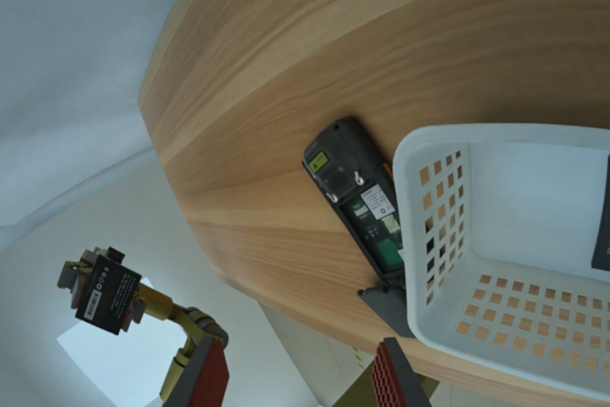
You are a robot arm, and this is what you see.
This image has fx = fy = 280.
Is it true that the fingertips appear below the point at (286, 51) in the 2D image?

Yes.

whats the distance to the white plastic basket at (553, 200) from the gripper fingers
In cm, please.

Roughly 17.2 cm.

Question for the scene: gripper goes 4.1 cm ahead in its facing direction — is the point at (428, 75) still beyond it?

Yes.

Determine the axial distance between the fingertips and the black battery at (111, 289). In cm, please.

Roughly 11.3 cm.

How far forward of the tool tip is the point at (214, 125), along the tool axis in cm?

Roughly 32.2 cm.

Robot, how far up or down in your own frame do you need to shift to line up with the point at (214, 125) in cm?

Up 10.9 cm.

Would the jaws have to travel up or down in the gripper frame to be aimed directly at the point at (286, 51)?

Up.

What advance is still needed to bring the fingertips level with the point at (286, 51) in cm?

Roughly 17.5 cm.

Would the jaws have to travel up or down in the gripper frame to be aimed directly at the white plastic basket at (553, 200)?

Up.

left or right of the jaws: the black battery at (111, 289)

Left.

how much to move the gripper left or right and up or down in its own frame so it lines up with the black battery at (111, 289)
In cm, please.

Left 19.3 cm and down 4.6 cm.

